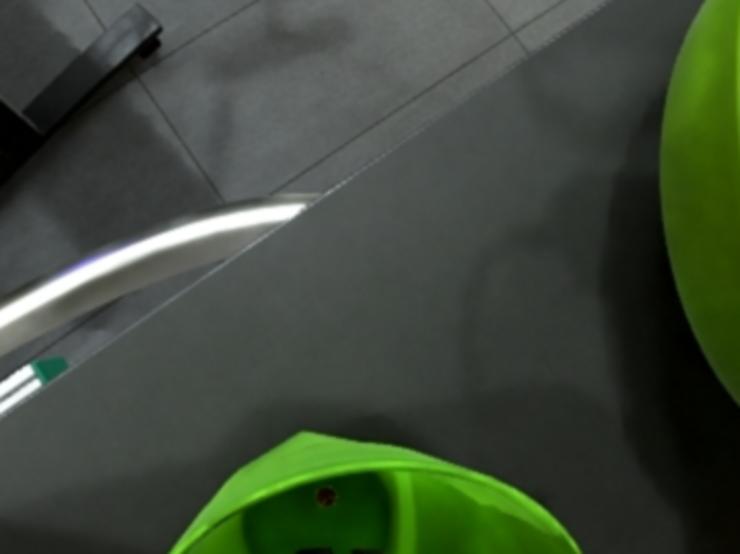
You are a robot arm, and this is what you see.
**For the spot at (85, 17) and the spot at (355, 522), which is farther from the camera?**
the spot at (85, 17)

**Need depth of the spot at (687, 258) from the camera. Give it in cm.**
17.5 cm

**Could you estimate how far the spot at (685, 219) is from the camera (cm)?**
17.1 cm

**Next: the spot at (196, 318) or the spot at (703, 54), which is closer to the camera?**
the spot at (703, 54)

